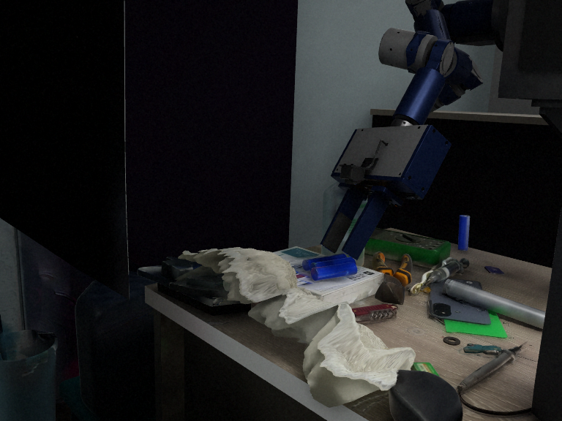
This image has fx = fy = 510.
### Order the red handled knife @ 389,310 and the white cloth @ 356,373 by distance to the camera: which is closest?
white cloth

### how far away is the green sheet @ 462,328 from the white cloth @ 356,373
Give it in m.
0.231

### What depth does the camera see the green sheet @ 462,328 at (m)?
0.618

